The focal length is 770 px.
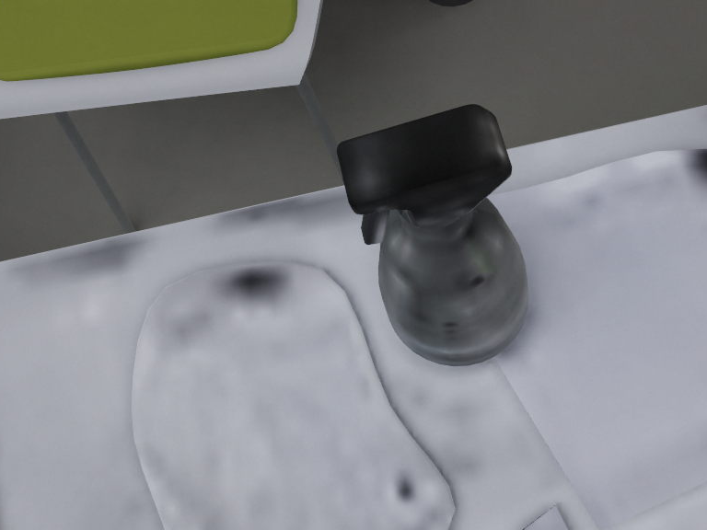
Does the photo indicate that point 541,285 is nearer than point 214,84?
Yes

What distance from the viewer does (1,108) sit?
0.917 meters

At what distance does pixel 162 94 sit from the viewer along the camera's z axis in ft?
2.950

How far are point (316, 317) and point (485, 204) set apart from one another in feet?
0.489

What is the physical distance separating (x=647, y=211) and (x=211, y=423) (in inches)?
11.10

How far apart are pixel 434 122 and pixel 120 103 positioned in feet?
2.353

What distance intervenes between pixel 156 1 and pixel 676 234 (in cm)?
68.6

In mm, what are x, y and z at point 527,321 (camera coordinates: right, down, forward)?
(102, 33, 451)

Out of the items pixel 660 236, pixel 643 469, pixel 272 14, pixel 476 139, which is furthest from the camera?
pixel 272 14

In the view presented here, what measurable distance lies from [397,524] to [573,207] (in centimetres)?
21.1

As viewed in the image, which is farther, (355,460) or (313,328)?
(313,328)

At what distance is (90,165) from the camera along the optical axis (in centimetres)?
114.7

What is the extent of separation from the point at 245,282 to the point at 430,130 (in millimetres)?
225

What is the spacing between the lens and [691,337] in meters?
0.434

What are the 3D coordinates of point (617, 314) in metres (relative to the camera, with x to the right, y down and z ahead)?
(0.151, 0.028, 0.444)

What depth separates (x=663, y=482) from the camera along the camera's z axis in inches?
16.25

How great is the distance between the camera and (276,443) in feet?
1.440

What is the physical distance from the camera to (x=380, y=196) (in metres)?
0.274

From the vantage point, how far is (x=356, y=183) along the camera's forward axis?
27.6 cm

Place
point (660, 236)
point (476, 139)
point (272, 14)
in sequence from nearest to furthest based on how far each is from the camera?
point (476, 139) < point (660, 236) < point (272, 14)

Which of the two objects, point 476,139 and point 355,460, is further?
point 355,460

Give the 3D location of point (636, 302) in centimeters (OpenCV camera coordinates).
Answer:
(16.2, 2.1, 44.4)

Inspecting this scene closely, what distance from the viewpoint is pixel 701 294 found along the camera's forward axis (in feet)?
1.442
